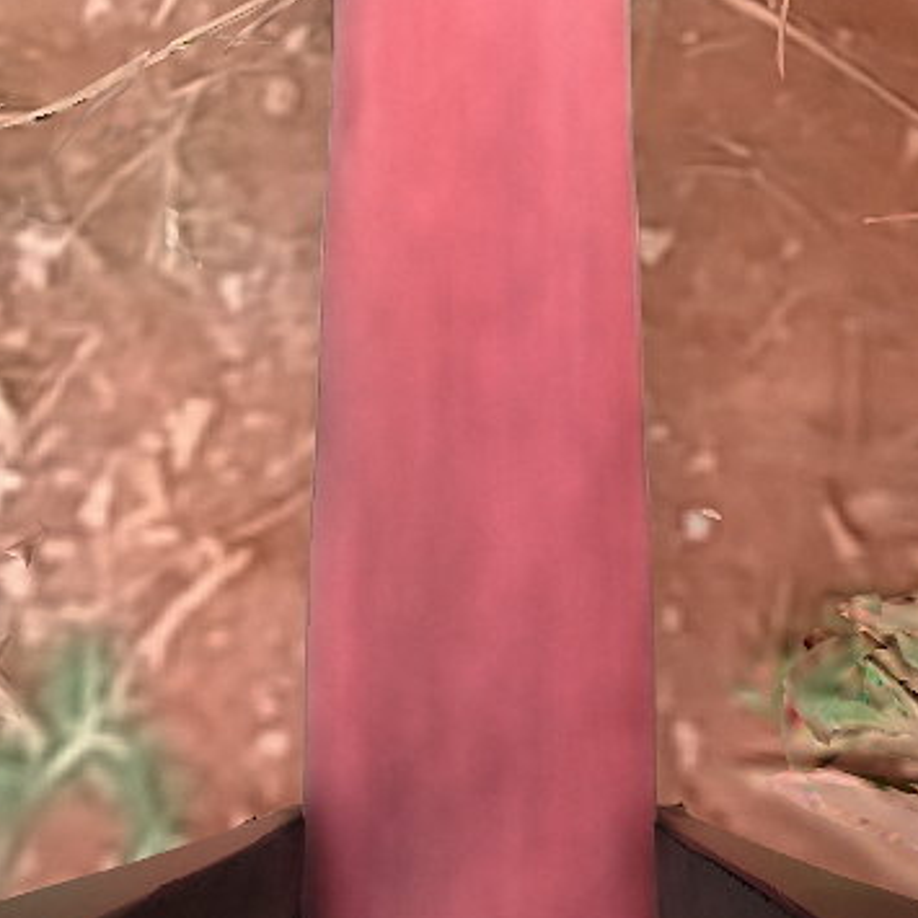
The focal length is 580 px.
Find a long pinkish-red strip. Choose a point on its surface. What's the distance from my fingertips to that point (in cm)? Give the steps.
Where the fingertips would meet: at (479, 861), depth: about 7.1 cm
Long pinkish-red strip: at (546, 849), depth: about 6.1 cm
Forward = object depth - fingertip depth = 6.1 - 7.1 = -1.0 cm
Right of the fingertips: about 0.7 cm
Down from the fingertips: about -1.0 cm
Distance = sqrt(forward^2 + right^2 + down^2) = sqrt((-1.0)^2 + 0.7^2 + (-1.0)^2) = 1.6 cm
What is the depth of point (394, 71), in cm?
7.3
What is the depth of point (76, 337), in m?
0.159
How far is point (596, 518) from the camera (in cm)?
6.7
